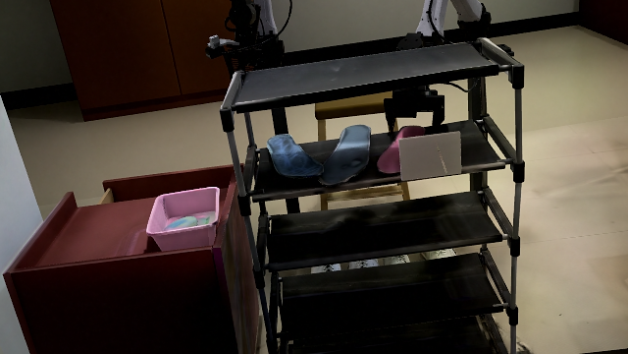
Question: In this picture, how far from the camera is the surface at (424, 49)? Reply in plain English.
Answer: It's roughly 137 centimetres from the lens.

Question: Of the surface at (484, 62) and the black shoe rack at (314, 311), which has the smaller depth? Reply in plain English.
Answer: Should be the surface at (484, 62).

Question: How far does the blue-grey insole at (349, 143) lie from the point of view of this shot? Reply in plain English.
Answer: 143 centimetres from the camera.

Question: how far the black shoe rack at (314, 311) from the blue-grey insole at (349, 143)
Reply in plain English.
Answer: Around 40 centimetres, point to point.

